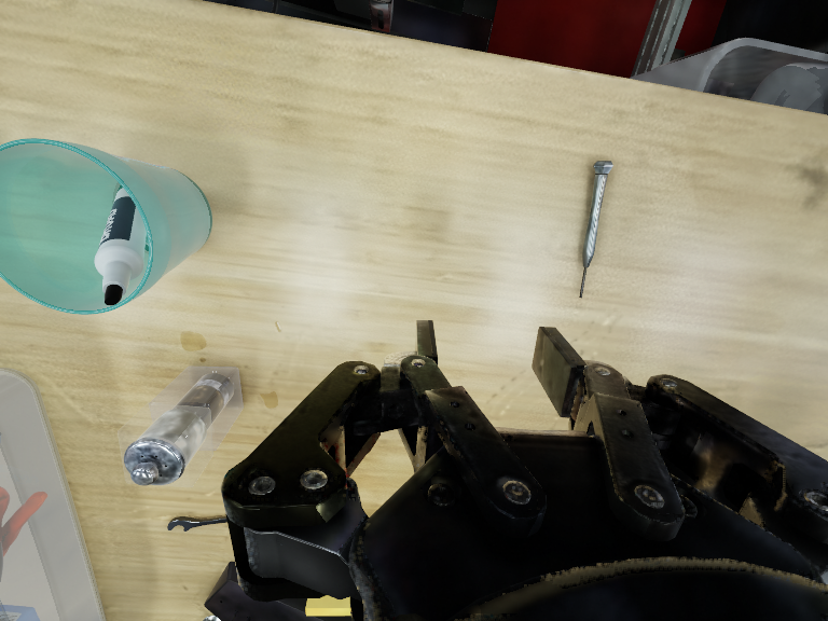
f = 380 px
(1) Does the end effector have to travel left to line up with the small clear container at pixel 167,453?
Solution: yep
(2) Tell me the sideways offset of the surface at 643,168 relative to the end effector. [centimetres] Count right as positive.
Solution: +11.6
(3) How far ahead, along the approach direction, is the small clear container at pixel 167,453 from the gripper fingers? [centimetres]
Solution: 0.9
(4) What is the Euclidean distance from the gripper fingertips to the surface at 473,111? [centimetres]
Solution: 14.5
(5) gripper to the surface at 646,267 move?? left right up down fwd back
[centimetres] Count right and down and forward as positive.
Solution: [+13.2, -0.8, +10.3]
(6) Is the gripper going to be short of the surface at 643,168 even after moving 20 cm in the direction it points?
Solution: nope
